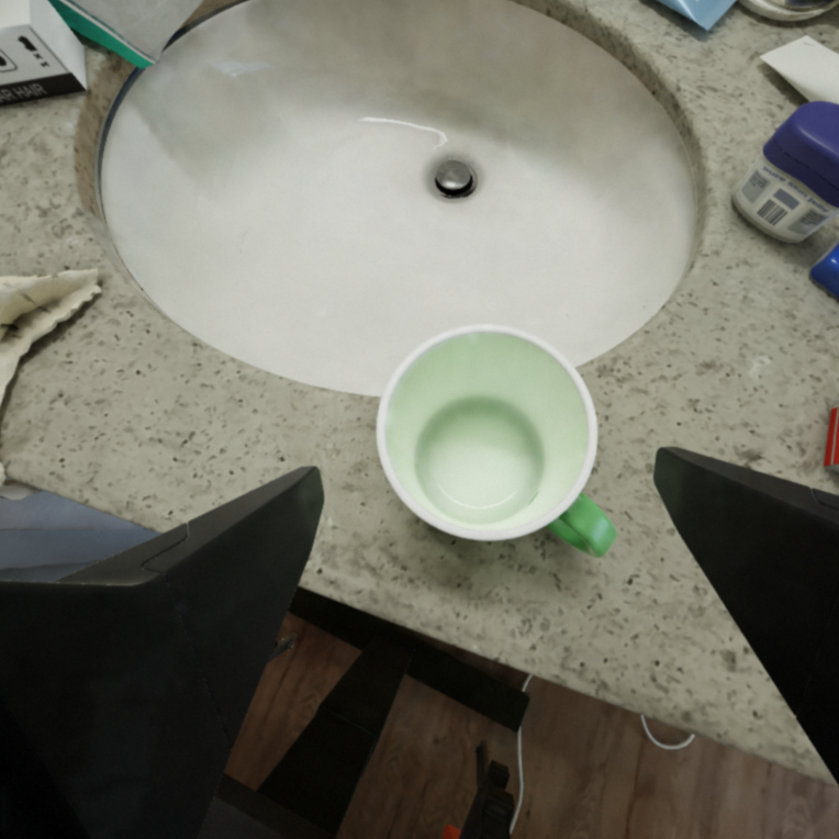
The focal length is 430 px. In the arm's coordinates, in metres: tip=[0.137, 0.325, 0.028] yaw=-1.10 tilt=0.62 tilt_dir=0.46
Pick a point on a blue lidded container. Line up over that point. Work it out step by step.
Blue lidded container: pixel (772, 194)
Spot straight below the gripper: (477, 500)
Offset right in the picture ~ 0.178 m
Offset up in the picture ~ 0.161 m
Picture right, in the arm's axes = (cos(yaw), sin(yaw)) = (cos(-1.10), sin(-1.10)) = (0.454, -0.891)
Picture up, in the arm's axes = (-sin(yaw), cos(yaw)) = (0.891, 0.454)
Move = offset right * picture right + offset up * picture up = 0.178 * (0.454, -0.891) + 0.161 * (0.891, 0.454) = (0.224, -0.086) m
Goal = tip + move = (0.137, 0.325) + (0.224, -0.086) = (0.361, 0.239) m
Length of the move = sqrt(0.224**2 + (-0.086)**2) = 0.240 m
Already lined up (within 0.02 m)? 0.240 >= 0.02, so no
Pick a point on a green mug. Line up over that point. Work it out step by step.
Green mug: pixel (506, 425)
Spot straight below the gripper: (477, 500)
Offset right in the picture ~ 0.019 m
Offset up in the picture ~ 0.039 m
Picture right, in the arm's axes = (cos(yaw), sin(yaw)) = (cos(-1.10), sin(-1.10)) = (0.454, -0.891)
Picture up, in the arm's axes = (-sin(yaw), cos(yaw)) = (0.891, 0.454)
Move = offset right * picture right + offset up * picture up = 0.019 * (0.454, -0.891) + 0.039 * (0.891, 0.454) = (0.043, 0.001) m
Goal = tip + move = (0.137, 0.325) + (0.043, 0.001) = (0.180, 0.326) m
Length of the move = sqrt(0.043**2 + 0.001**2) = 0.043 m
Already lined up (within 0.02 m)? 0.043 >= 0.02, so no
